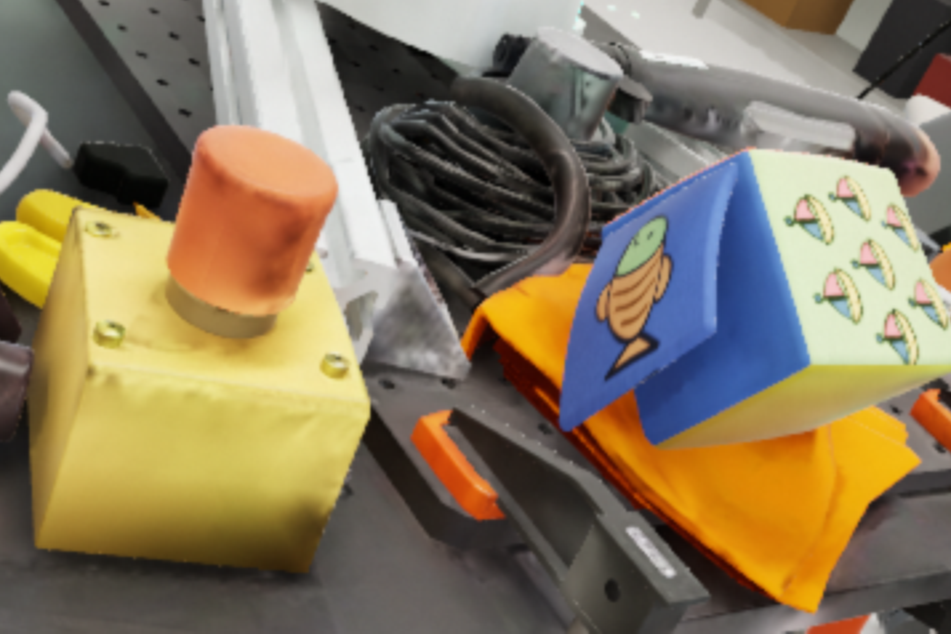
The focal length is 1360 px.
How wide is the colourful cloth cube at 843,283 (millimeters)? -> 129 mm.
What's the camera's distance to the colourful cloth cube at 843,283 (millimeters)? -> 425 mm.
Give me the range from the camera to the yellow emergency stop box at 211,328. (Unit: millimeters) -> 344 mm.
